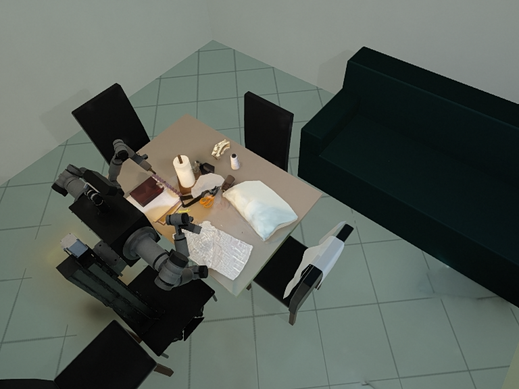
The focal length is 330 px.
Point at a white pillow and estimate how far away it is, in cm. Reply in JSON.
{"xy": [262, 208], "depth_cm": 187.7}
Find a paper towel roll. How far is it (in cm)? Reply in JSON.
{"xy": [181, 171], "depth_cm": 194.6}
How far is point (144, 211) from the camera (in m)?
2.001
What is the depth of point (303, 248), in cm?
218.0
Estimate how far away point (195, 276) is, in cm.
159.6
